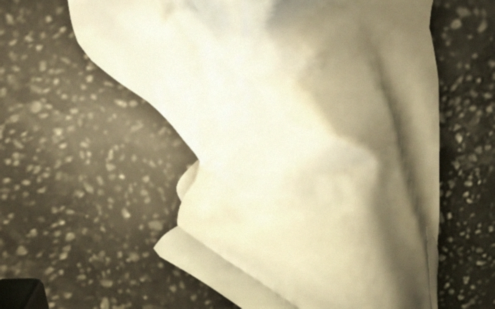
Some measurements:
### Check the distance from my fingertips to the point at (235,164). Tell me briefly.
It measures 0.028m.

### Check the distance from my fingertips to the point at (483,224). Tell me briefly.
It measures 0.076m.

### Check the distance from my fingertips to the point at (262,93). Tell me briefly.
It measures 0.037m.

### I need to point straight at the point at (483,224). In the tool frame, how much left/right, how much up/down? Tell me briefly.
The gripper should go 0.058m right and 0.018m down.

